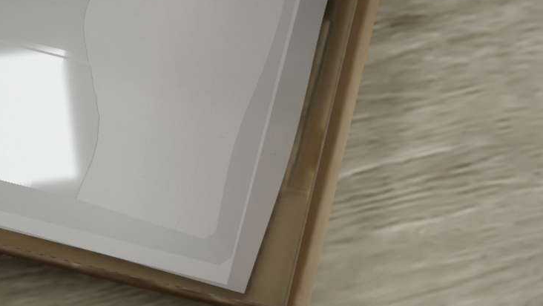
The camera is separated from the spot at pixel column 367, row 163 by 59 cm.
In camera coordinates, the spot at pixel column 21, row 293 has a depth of 58 cm.
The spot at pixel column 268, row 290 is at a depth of 58 cm.
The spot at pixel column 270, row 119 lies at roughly 58 cm from the camera.
